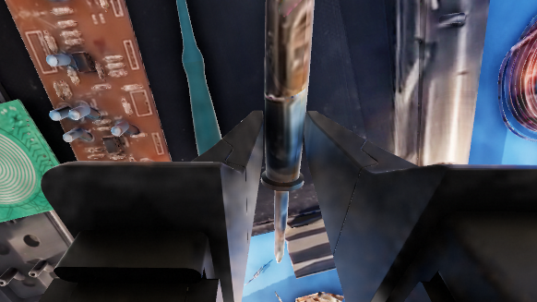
Question: What distance is the copper wire coil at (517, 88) from the robot's fingertips? Measure in centimetres. Format: JSON
Answer: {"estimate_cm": 17.1}

